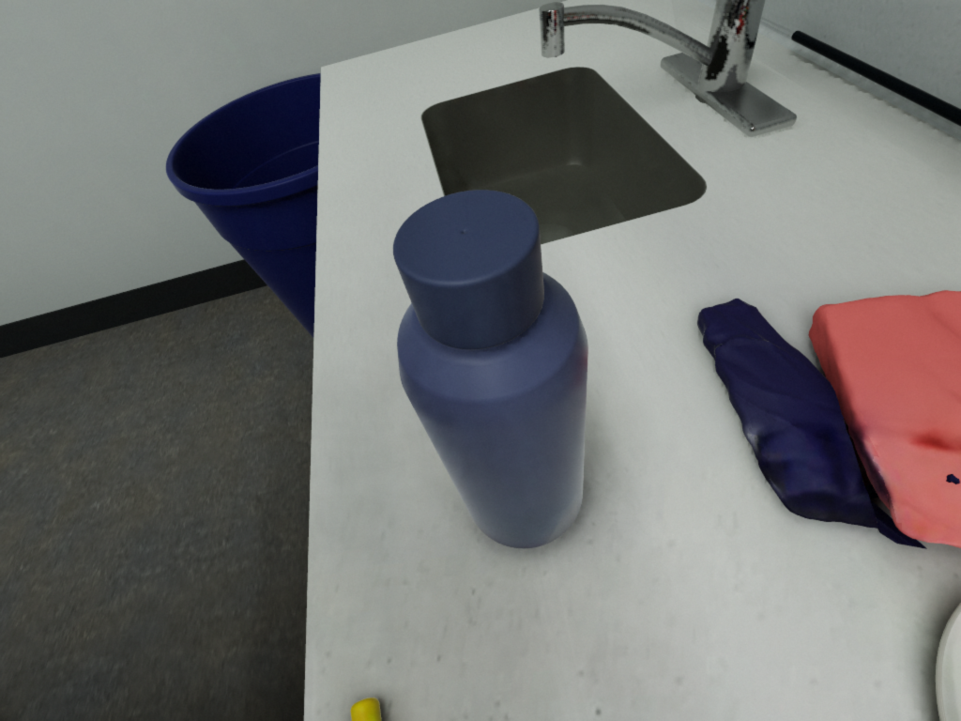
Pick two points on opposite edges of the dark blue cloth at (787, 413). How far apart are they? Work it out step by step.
Physical size ≈ 15.3 cm
Edges: (723, 303), (852, 524)
Size in the image = sqrt((852 - 723)^2 + (524 - 303)^2) = 256 px
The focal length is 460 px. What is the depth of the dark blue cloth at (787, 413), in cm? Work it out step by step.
Depth = focal length * physical size / size in the image = 460 * 15.3 / 256 = 27.5 cm
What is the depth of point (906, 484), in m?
0.23
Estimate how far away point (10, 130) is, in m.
1.31
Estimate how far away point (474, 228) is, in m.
0.13
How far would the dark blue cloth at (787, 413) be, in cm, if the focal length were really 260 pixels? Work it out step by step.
Depth = focal length * physical size / size in the image = 260 * 15.3 / 256 = 15.5 cm
